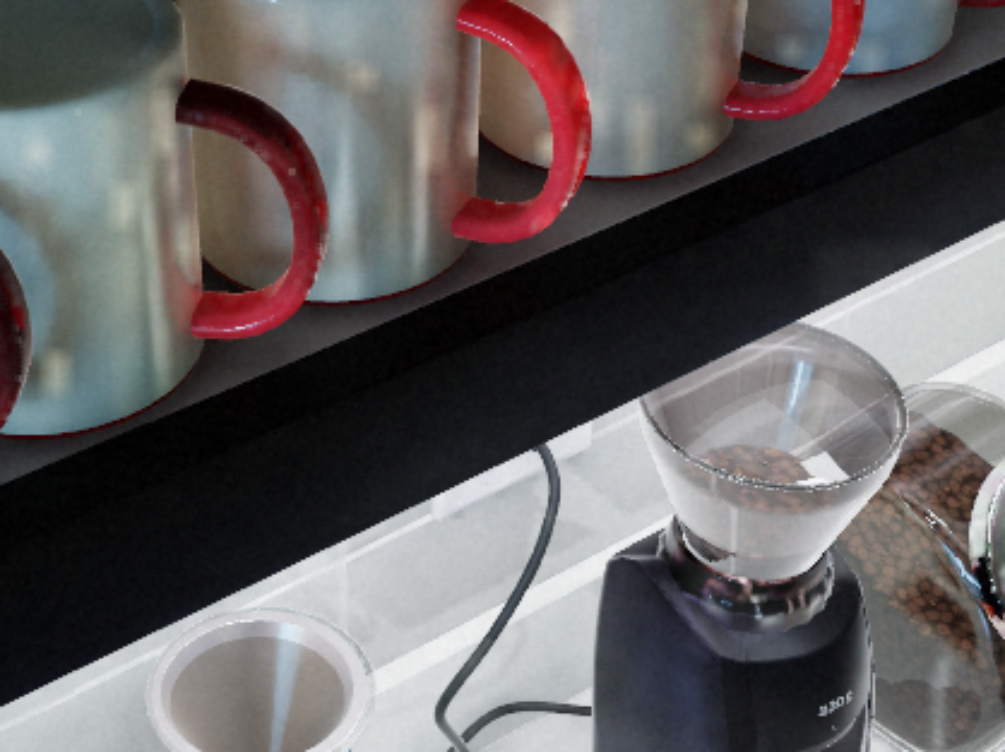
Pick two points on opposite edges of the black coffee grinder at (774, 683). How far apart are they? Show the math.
Physical size ~ 15.5 cm
Opposite edges: (591, 665), (874, 694)
Size in the image = sqrt((874 - 591)**2 + (694 - 665)**2) = 284 px
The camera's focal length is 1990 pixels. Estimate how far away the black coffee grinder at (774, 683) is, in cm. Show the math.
Distance = focal length * physical size / size in the image = 1990 * 15.5 / 284 = 108.6 cm
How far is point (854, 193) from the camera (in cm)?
60.1
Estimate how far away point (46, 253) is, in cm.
46.6
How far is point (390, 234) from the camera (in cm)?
53.2
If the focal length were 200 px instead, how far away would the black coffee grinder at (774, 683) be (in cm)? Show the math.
Distance = focal length * physical size / size in the image = 200 * 15.5 / 284 = 10.9 cm
